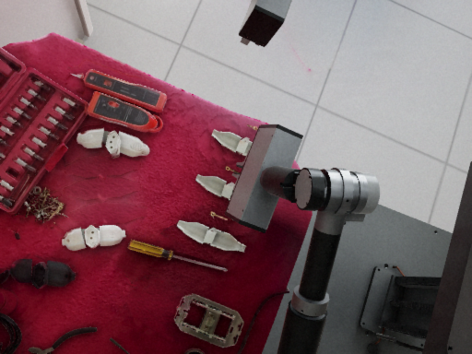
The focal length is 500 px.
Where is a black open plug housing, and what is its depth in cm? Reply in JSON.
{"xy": [21, 267], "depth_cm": 82.9}
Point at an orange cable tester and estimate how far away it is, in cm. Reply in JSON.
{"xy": [143, 123], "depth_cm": 89.2}
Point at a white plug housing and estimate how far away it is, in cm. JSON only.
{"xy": [218, 241], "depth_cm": 90.1}
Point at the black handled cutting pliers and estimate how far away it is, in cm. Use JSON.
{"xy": [55, 345], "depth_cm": 82.0}
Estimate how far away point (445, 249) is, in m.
1.425
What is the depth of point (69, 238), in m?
0.850
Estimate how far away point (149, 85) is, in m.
0.935
